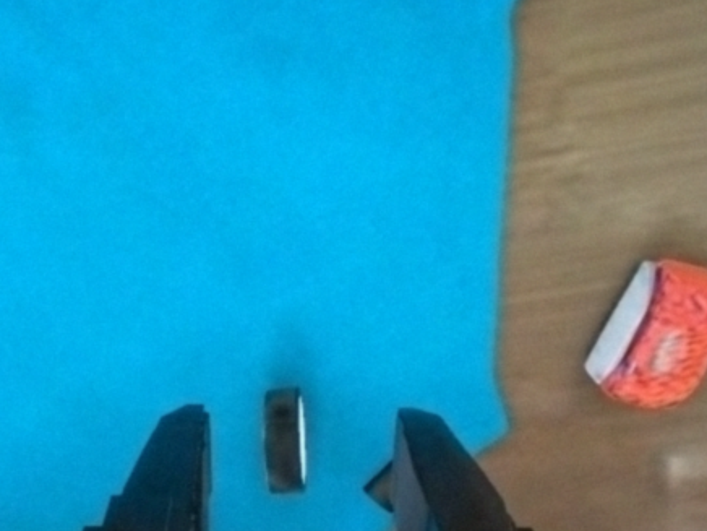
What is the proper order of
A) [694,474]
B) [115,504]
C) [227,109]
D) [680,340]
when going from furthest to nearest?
[694,474] → [680,340] → [227,109] → [115,504]

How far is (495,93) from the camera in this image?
266mm

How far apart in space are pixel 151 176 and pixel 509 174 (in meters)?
0.127

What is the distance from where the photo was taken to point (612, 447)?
0.332 metres

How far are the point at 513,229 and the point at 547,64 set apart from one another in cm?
5.8

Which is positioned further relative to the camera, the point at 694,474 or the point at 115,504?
the point at 694,474

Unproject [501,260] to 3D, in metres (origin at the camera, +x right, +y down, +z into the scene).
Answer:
(0.054, -0.001, 0.293)

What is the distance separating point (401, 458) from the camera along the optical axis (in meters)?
0.167

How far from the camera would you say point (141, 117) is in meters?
0.257

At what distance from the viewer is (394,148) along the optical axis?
27.0cm

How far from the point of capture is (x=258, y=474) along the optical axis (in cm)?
32.0

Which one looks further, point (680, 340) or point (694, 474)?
point (694, 474)

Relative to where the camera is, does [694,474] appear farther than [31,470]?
Yes

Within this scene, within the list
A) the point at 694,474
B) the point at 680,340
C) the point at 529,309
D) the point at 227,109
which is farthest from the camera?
the point at 694,474

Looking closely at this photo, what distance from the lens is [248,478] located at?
0.320 meters

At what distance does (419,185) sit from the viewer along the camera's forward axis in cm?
27.6

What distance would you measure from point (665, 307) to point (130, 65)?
199 mm

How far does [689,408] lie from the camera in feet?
1.074

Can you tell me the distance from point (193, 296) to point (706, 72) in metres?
0.192

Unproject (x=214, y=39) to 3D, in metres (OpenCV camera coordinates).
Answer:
(-0.046, -0.074, 0.249)

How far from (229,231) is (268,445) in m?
0.079

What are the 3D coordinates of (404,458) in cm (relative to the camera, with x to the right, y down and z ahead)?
(1.1, 4.2, 16.4)

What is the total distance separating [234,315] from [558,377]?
13.3cm
